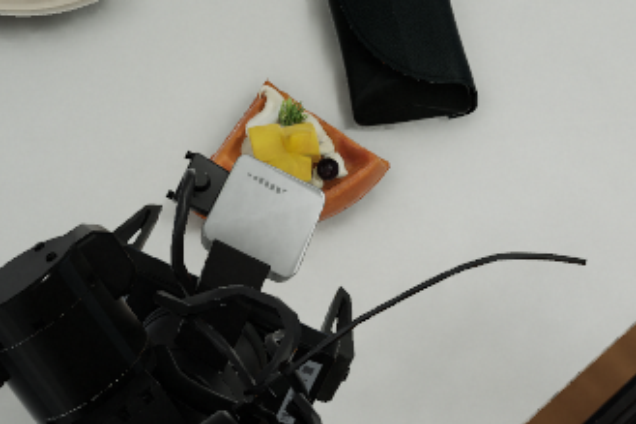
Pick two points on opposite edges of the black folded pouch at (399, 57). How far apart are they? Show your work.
True span: about 6.8 cm
Opposite edges: (344, 70), (461, 43)
Span in pixels = sqrt((461 - 344)^2 + (70 - 43)^2) = 120 px
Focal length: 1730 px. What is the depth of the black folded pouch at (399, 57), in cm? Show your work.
Depth = focal length * true span / span in pixels = 1730 * 6.8 / 120 = 98.0 cm
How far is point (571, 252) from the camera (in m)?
0.966
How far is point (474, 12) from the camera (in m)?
0.998
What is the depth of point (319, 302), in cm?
95.8
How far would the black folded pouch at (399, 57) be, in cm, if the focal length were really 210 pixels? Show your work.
Depth = focal length * true span / span in pixels = 210 * 6.8 / 120 = 11.9 cm
